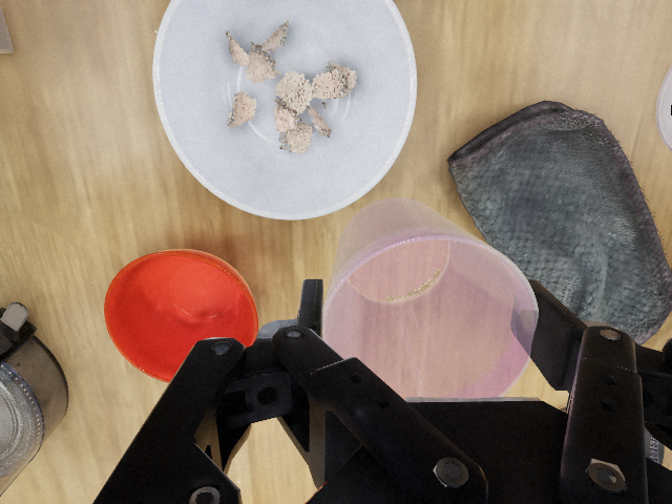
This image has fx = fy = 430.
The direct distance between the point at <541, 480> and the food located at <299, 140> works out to 27 centimeters.
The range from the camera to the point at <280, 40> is 28 centimeters.
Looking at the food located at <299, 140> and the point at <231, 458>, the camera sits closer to the point at <231, 458>.
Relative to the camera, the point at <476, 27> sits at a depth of 29 centimeters.
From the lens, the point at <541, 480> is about 8 centimeters away.
